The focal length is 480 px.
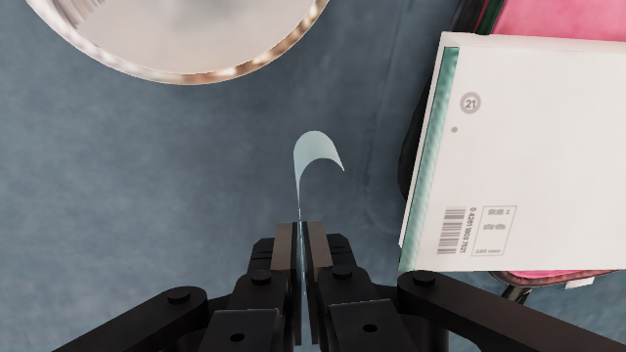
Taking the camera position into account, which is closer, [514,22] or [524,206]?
[514,22]

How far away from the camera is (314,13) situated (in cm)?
11.6

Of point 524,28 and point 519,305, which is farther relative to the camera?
point 524,28

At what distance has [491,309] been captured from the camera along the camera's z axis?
96 millimetres

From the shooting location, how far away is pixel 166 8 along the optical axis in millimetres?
158

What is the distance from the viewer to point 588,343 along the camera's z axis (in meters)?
0.08

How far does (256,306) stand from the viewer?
0.333ft

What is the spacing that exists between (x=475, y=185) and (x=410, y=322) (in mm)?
124

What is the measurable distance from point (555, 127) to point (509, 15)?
5.1cm

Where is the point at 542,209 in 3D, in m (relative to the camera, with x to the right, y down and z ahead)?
(0.108, 0.016, 0.225)

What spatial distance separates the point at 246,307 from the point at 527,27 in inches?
6.78

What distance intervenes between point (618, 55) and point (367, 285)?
15.4 cm

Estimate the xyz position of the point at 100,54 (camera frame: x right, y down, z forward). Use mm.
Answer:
(-50, -28, 112)

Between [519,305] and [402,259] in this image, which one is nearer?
[519,305]

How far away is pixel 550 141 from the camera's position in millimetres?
207

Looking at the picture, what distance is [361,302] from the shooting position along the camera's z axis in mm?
91

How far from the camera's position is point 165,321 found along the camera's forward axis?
9.8 cm
